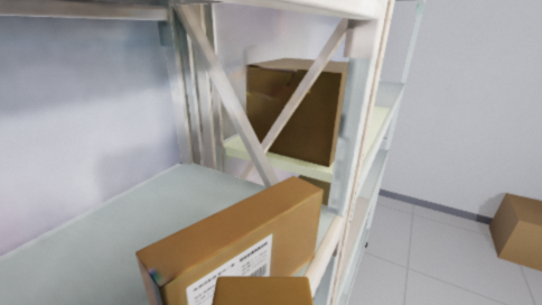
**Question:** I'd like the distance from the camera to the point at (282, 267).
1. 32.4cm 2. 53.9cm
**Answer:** 1

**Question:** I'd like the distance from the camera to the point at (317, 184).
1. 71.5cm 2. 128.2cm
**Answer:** 2

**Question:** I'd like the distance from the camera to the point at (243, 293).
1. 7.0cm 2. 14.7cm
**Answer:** 2

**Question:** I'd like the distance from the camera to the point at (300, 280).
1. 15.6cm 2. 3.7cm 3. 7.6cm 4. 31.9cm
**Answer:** 1

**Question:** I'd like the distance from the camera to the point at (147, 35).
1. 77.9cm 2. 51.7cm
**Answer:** 2

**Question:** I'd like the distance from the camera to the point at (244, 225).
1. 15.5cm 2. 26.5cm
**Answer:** 2

